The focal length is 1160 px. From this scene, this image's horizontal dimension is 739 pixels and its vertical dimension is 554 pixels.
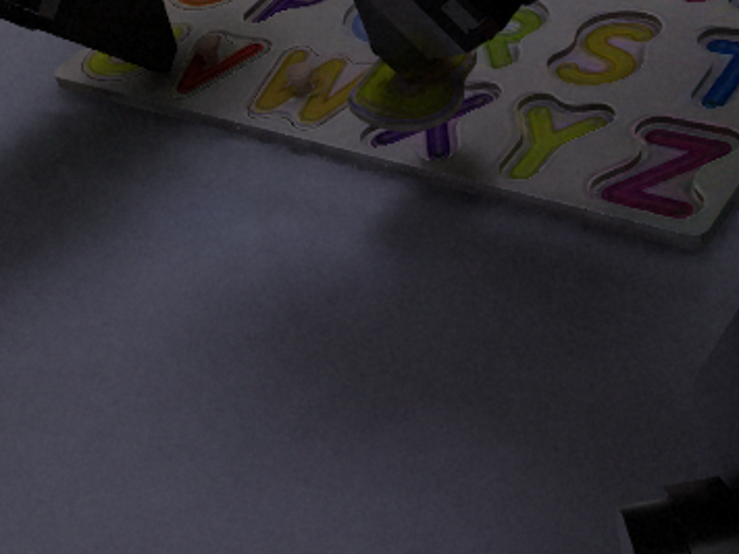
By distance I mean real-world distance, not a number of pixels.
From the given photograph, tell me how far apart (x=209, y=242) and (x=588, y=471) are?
16.7cm

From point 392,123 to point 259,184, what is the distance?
0.084 metres

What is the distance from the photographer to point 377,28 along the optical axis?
350mm

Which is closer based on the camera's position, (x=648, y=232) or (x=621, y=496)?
(x=621, y=496)

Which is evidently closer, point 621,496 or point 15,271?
point 621,496

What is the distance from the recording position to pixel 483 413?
0.329m

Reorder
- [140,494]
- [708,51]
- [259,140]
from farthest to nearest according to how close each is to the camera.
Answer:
[259,140] > [708,51] > [140,494]

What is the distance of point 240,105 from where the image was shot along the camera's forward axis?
458 mm

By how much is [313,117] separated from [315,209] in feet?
0.152

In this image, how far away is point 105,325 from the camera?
391 mm

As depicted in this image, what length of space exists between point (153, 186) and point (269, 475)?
6.14 inches

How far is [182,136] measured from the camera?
46.3cm

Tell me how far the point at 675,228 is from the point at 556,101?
81 millimetres

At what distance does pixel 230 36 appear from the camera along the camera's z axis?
49.8 cm

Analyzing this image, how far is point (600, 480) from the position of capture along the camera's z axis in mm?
305

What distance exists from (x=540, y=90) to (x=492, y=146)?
1.33 inches

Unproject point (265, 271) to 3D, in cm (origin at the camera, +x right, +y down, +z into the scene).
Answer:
(-3.5, -0.2, 39.3)

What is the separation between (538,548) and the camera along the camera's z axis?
29.4 cm

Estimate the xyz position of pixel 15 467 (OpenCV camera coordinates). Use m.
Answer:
(-0.109, 0.059, 0.353)

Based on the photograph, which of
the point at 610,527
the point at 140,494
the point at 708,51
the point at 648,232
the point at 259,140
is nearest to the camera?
the point at 610,527

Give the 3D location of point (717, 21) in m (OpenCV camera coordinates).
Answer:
(0.126, -0.092, 0.426)

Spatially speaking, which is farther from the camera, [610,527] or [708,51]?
[708,51]

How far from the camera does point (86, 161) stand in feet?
1.528
